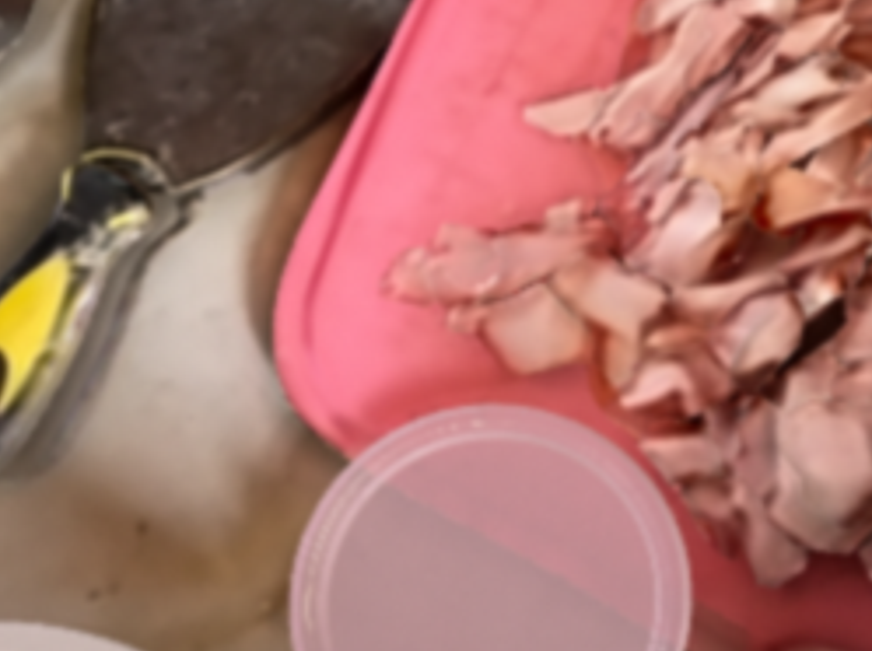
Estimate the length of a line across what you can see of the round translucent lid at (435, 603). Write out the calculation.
Real size ~ 11.9 cm
Edges: (291, 603), (689, 603)
Size in the image = 689 - 291 = 398 px
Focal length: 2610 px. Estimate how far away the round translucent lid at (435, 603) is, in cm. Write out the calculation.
Distance from the camera = focal length * real size / size in the image = 2610 * 11.9 / 398 = 78.0 cm
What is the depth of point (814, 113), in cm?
78.5
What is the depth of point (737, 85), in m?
0.80
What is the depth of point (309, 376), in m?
0.80
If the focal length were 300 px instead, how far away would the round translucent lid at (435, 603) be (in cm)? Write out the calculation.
Distance from the camera = focal length * real size / size in the image = 300 * 11.9 / 398 = 9.0 cm
